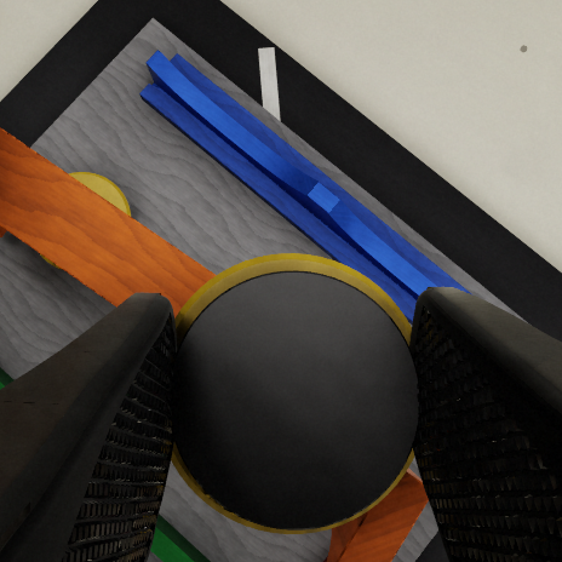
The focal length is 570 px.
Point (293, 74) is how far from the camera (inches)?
11 inches

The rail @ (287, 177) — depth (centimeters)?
24 centimeters

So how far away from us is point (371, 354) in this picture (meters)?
0.08 meters

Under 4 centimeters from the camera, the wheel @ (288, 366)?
no

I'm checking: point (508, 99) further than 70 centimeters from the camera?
no

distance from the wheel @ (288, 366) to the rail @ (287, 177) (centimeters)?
17 centimeters

